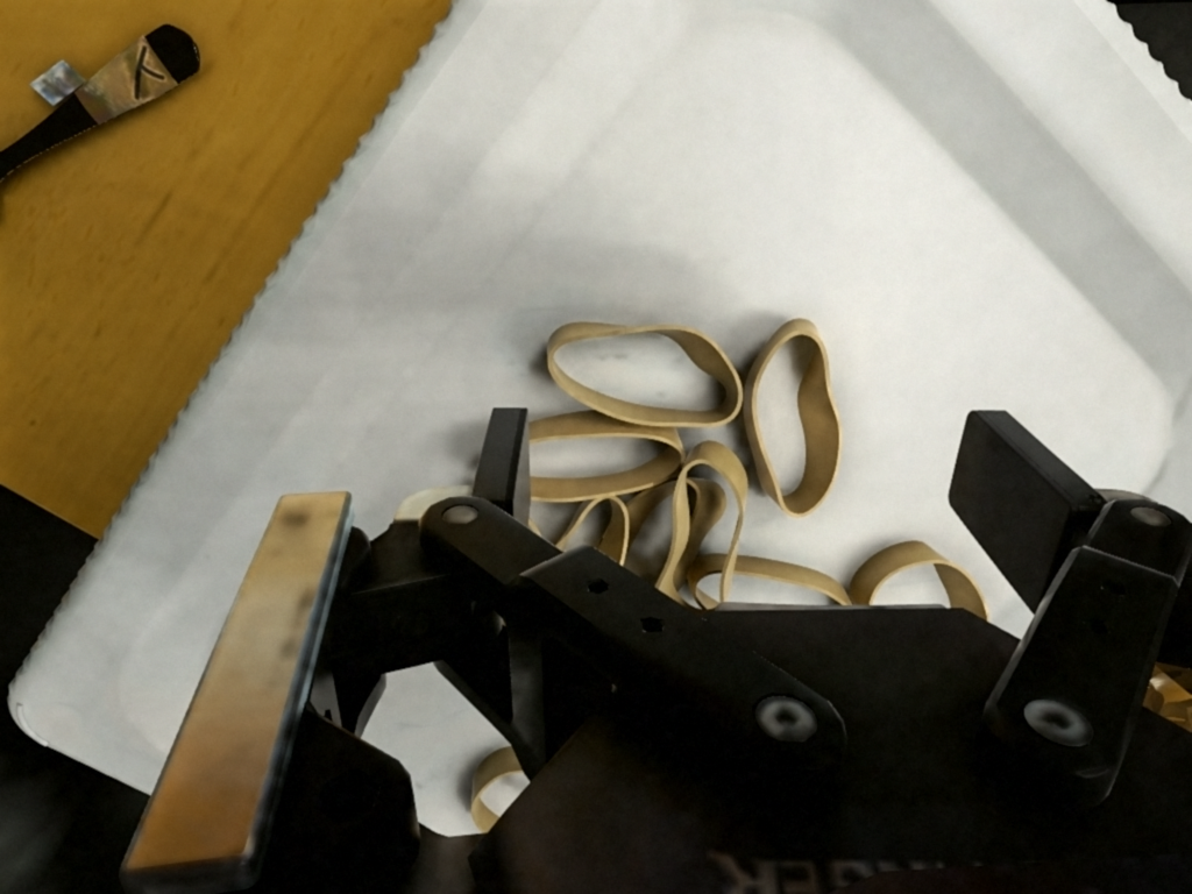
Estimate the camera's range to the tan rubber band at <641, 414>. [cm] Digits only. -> 21.7
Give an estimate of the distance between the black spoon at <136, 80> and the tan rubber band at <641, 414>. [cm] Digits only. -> 25.5
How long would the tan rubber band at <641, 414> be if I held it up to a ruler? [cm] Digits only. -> 4.9
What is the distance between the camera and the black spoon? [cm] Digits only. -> 31.9
